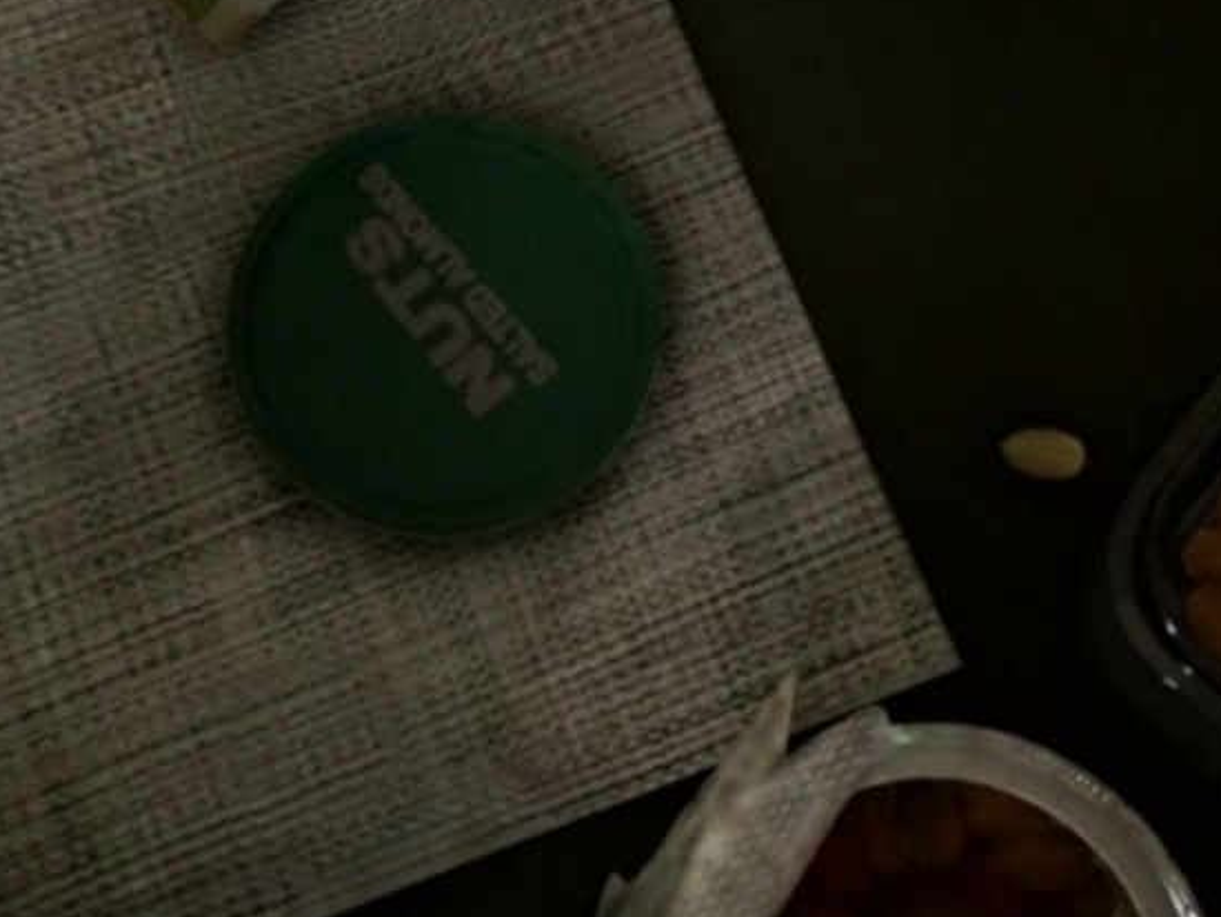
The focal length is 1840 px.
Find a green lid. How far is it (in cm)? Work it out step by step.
Position in the image: (487, 387)
Edges: (226, 326), (661, 326)
Size in pixels = 661 - 226 = 435 px
Physical size ~ 8.5 cm
Depth = focal length * physical size / size in pixels = 1840 * 8.5 / 435 = 36.0 cm
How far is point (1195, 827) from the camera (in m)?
0.344
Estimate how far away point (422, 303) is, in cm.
36.2
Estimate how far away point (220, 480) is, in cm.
36.0
